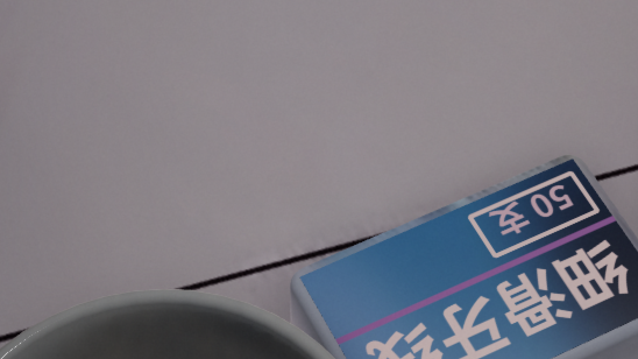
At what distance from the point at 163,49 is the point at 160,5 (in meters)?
0.016

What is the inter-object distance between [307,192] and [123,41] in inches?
2.87

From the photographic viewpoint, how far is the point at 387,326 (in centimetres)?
43.2

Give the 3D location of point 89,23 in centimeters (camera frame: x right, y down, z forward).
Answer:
(-6.6, -4.4, 52.0)

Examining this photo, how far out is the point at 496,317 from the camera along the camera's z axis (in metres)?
0.433

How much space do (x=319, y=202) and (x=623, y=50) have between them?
0.100 meters

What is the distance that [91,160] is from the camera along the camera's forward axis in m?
0.495

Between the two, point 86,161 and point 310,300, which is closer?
point 310,300

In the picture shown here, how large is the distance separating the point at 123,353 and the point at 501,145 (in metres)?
0.134

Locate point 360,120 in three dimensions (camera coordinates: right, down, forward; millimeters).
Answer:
(11, -16, 503)

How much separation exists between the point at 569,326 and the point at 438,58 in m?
0.111

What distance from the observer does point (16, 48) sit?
0.515 meters

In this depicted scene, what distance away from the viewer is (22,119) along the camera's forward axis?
502 millimetres

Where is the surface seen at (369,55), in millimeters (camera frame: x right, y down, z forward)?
(14, -35, 515)

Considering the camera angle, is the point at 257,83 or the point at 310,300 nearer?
the point at 310,300

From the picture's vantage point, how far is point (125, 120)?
50.2 cm

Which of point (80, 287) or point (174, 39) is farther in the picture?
point (174, 39)

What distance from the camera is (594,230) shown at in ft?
1.466

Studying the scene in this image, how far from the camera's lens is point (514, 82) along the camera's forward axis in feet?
1.675

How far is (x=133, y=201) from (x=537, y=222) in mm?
111

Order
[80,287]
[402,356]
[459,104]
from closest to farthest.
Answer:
[402,356] < [80,287] < [459,104]

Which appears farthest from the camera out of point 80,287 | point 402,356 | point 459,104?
point 459,104

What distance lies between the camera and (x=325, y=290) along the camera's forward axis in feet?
1.433
